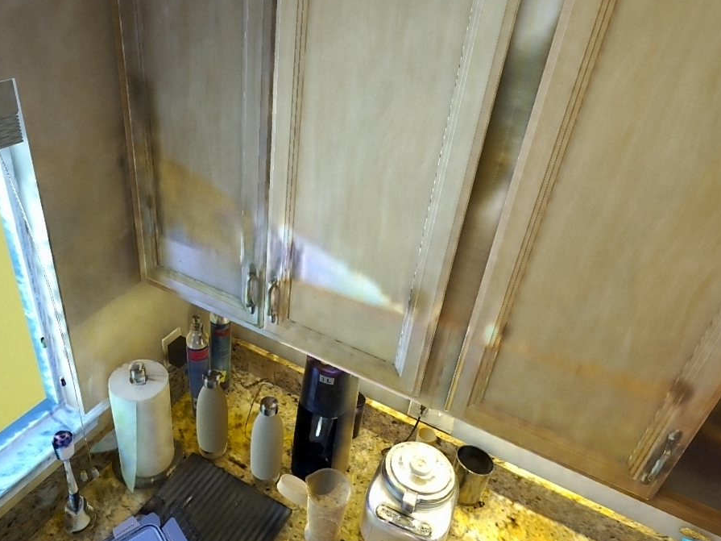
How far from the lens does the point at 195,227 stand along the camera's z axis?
1.142m

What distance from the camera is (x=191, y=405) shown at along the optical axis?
162.1 cm

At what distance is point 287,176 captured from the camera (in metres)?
0.970

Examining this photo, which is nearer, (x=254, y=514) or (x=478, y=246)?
(x=478, y=246)

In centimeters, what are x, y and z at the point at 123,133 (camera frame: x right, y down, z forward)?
(-49.9, -28.9, 111.4)

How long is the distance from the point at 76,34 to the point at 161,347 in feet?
2.796

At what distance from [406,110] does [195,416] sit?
1.135 metres

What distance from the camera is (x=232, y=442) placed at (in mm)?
1537

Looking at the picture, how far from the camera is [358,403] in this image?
5.033ft

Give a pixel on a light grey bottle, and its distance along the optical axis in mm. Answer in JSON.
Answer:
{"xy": [270, 465], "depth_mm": 1384}

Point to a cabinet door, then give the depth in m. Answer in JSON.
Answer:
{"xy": [383, 224], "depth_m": 0.942}

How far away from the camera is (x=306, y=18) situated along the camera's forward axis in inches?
32.64

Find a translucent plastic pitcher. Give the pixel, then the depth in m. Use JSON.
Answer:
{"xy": [317, 533], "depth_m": 1.289}

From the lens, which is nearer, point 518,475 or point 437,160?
point 437,160

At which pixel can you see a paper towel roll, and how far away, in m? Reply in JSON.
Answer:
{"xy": [144, 422], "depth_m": 1.275}

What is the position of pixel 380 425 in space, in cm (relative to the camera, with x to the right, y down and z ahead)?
(5.3, 44.4, 161.5)

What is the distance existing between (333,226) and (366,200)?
89 mm

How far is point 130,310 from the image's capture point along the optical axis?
1.322 m

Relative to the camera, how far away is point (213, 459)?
147.9cm

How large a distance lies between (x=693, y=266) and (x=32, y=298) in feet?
3.856

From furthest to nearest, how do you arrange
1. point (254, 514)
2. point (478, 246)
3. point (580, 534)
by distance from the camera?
point (580, 534)
point (254, 514)
point (478, 246)
